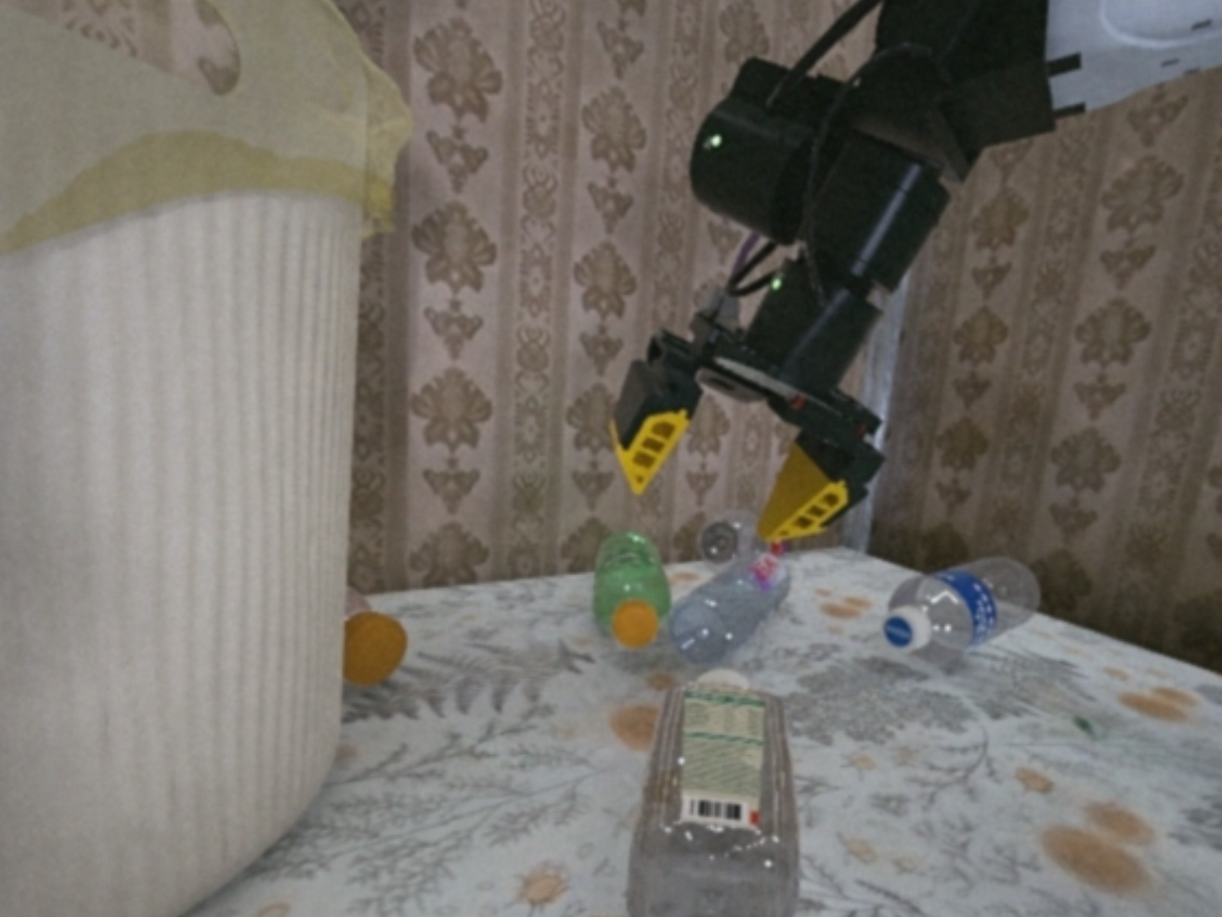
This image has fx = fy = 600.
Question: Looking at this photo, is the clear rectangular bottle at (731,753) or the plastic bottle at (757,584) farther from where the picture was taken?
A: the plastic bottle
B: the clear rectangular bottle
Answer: A

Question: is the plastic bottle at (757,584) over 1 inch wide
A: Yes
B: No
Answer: A

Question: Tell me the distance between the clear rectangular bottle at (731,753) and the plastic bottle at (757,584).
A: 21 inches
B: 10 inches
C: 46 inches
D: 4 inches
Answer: B

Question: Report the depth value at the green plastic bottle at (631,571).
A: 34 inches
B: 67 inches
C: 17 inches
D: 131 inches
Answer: C

